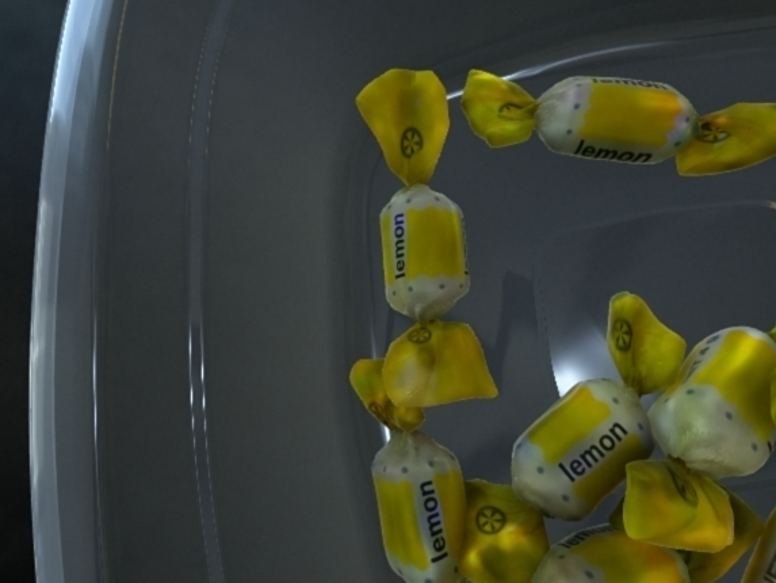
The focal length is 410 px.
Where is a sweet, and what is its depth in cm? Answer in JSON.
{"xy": [446, 349], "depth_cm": 7.0}
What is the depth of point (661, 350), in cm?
6.7
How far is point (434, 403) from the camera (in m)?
0.071
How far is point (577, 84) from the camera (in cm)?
7.4
